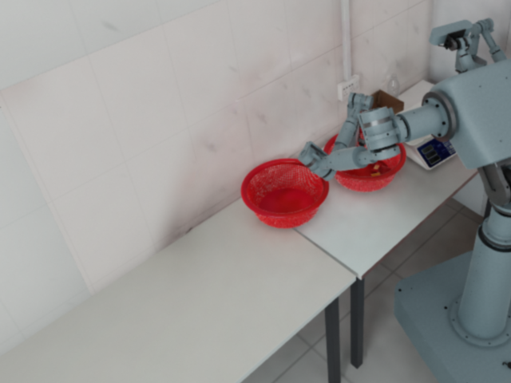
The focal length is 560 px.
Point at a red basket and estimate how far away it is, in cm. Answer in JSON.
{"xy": [303, 204], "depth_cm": 227.6}
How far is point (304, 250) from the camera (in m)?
2.082
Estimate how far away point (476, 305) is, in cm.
209.3
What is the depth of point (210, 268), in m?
2.040
